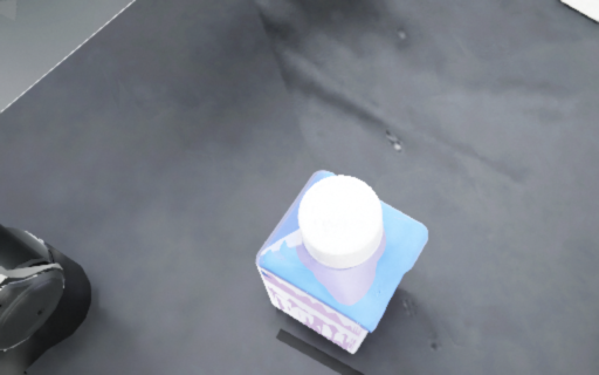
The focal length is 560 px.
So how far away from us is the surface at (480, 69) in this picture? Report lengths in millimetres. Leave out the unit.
505

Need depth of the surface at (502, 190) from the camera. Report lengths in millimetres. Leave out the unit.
461

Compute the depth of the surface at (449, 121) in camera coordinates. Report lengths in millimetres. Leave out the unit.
487

